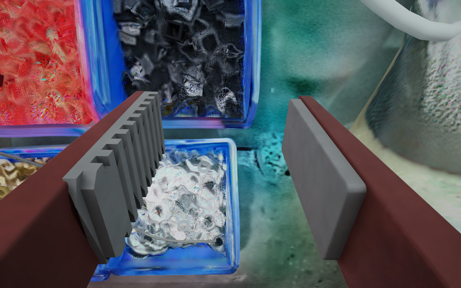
how far do the fingers have to go forward to get to the grey wire at (147, 234)
Use a full sentence. The approach depth from the fingertips to the grey wire at (147, 234) is about 87 mm.
If I want the jaws centered on the grey wire at (147, 234) vertically in the wrist view, how far up or down do I go? Use a full sentence. Seen from the wrist camera, the grey wire at (147, 234) sits off the gripper axis vertically, at 156 mm down.
Robot: what's my move to the point at (106, 22) in my own frame, on all axes? Use a full sentence. For the tool tip to get to the point at (106, 22), move it 87 mm to the left, 21 mm up and 129 mm forward.
Tell me how far the end effector's fingertips are from the point at (393, 78). Use a full sentence. The straight-line distance between the gripper tips and the point at (393, 78) is 150 mm.
How far away is the point at (147, 270) from the hand's fingertips? Use a full sentence. The straight-line distance between the gripper tips and the point at (147, 270) is 211 mm.
So is the grey wire at (147, 234) left of the fingers, or right of them? Use a full sentence. With respect to the fingers, the grey wire at (147, 234) is located on the left.
